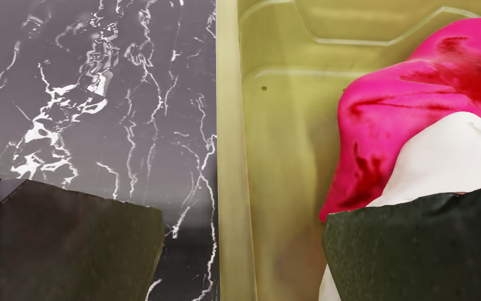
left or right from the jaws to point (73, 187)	left
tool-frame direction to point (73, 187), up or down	down
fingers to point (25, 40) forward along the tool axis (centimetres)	28
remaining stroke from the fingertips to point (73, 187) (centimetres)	14
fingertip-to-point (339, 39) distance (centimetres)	28
